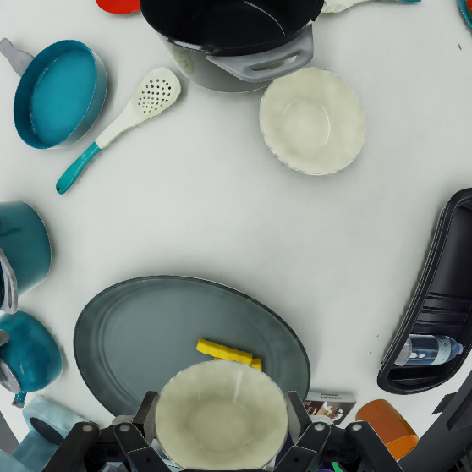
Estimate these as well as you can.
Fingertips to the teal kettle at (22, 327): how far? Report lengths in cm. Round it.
27 centimetres
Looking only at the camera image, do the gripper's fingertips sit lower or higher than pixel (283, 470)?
higher
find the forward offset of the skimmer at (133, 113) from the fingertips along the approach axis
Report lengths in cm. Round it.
5 centimetres
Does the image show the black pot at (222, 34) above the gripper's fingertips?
yes
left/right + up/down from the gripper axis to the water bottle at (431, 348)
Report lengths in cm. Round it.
right: 23 centimetres / down: 2 centimetres
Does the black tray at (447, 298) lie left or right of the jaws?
right
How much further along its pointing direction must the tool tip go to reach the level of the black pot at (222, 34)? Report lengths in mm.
24 millimetres
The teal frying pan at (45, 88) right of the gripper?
no
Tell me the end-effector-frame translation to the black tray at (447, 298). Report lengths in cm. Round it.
right: 26 centimetres / up: 3 centimetres / forward: 6 centimetres
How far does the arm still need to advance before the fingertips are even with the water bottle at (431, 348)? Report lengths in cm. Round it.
5 centimetres
